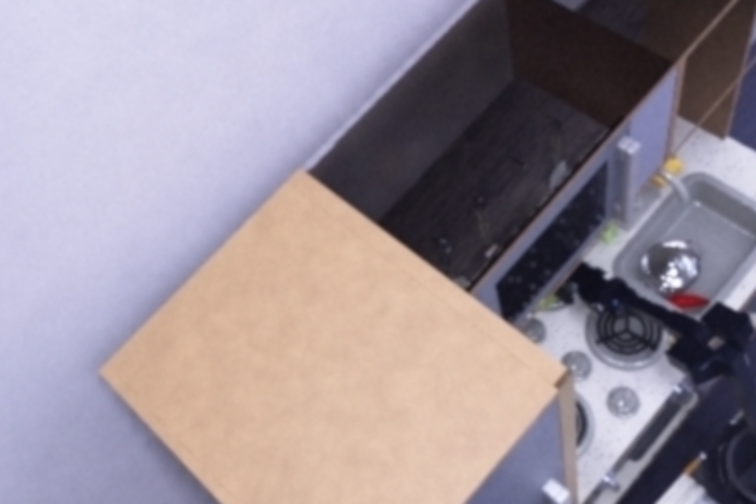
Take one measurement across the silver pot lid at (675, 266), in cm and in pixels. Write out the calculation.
Physical size ≈ 8.6 cm
Edges: (646, 266), (697, 266)
Size in pixels = 697 − 646 = 51 px
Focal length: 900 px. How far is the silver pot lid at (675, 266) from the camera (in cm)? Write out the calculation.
Depth = focal length × physical size / size in pixels = 900 × 8.6 / 51 = 151.8 cm
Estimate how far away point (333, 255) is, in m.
0.975
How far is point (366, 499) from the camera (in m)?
0.844
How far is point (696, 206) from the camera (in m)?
1.689
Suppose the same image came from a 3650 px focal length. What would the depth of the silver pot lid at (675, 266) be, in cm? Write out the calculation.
Depth = focal length × physical size / size in pixels = 3650 × 8.6 / 51 = 615.5 cm
